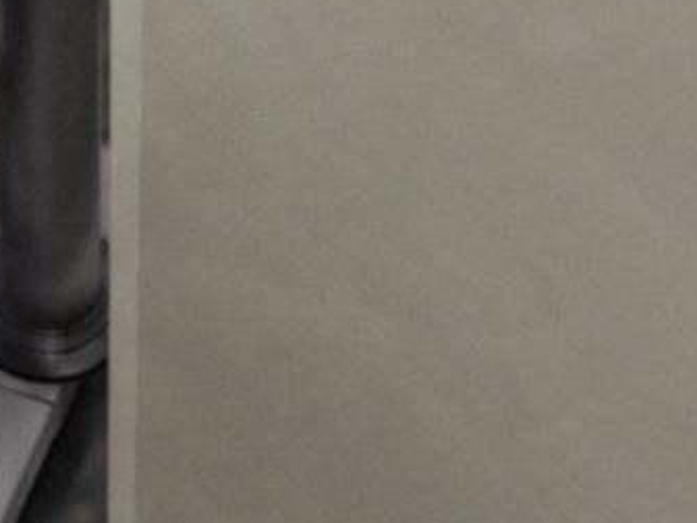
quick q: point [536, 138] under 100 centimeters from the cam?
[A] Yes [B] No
[A]
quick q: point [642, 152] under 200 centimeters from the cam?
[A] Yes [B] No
[A]
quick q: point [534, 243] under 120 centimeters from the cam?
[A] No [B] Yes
[B]
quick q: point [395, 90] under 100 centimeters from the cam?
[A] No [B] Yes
[B]
